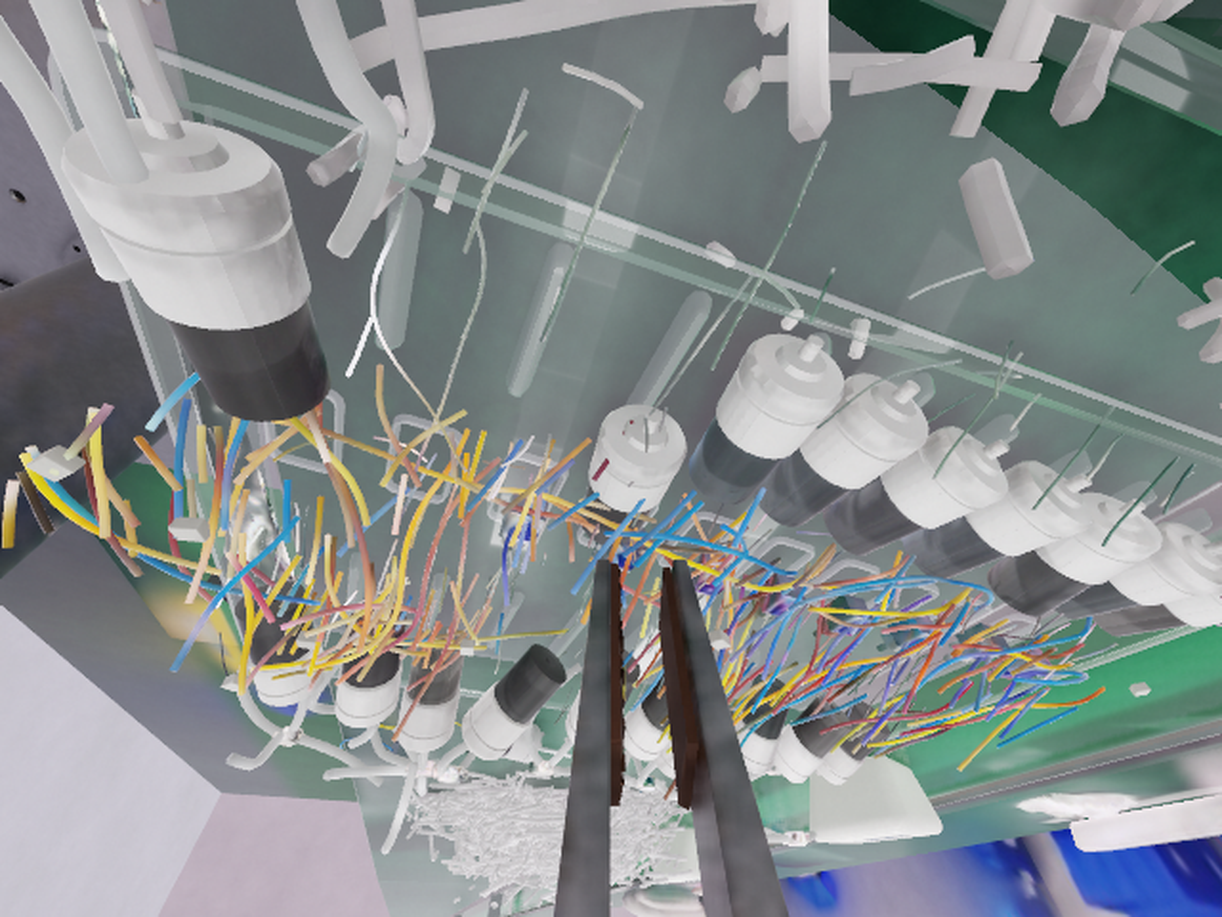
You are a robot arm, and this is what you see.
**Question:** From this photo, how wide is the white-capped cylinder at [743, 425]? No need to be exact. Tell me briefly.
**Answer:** About 3 cm across.

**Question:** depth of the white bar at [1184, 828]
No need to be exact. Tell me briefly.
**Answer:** 56 cm or so.

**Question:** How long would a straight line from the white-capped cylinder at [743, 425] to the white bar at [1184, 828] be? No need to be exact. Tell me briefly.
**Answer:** Around 93 cm.

